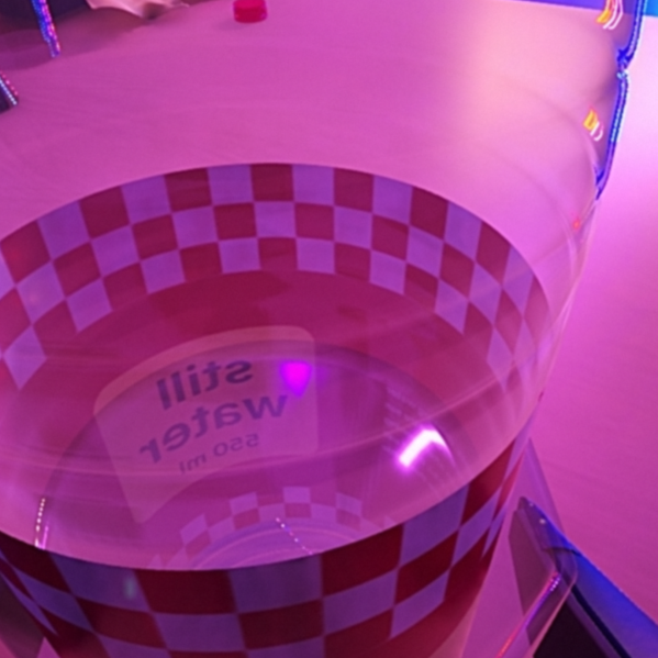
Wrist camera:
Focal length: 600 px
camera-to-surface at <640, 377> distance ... 10 inches
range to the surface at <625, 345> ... 10 inches
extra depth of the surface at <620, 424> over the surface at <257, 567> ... 7 inches
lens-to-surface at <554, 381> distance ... 10 inches
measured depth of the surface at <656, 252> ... 12 inches
